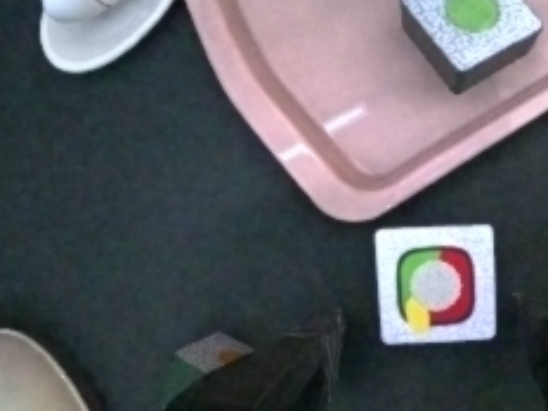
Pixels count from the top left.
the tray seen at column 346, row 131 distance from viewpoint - 15.8 cm.
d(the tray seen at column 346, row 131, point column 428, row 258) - 5.8 cm.
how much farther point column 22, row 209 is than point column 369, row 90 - 5.9 cm.
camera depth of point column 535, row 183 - 13.6 cm.
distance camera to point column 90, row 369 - 19.2 cm.
